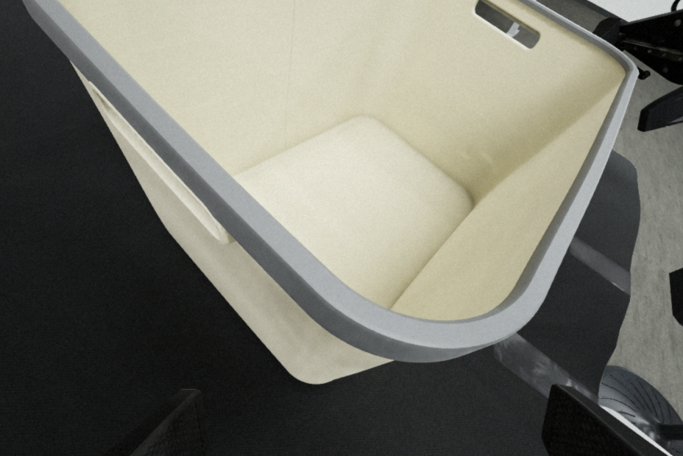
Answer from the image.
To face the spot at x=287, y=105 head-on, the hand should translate 0.077 meters to the left and 0.116 meters up.
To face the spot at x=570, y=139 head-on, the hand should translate 0.152 meters to the right and 0.079 meters up.
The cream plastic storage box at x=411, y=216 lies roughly 0.287 meters from the fingertips.
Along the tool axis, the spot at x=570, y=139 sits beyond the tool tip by 0.156 meters.
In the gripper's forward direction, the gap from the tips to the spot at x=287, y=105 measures 0.265 meters.
